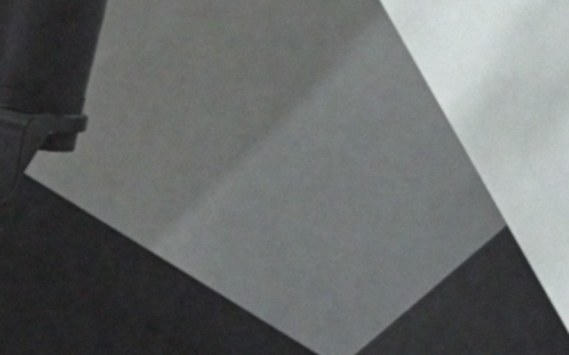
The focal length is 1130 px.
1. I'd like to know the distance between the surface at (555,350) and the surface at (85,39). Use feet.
3.1
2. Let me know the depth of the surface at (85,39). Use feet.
2.3
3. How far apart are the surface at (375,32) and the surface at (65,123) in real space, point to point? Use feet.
6.9
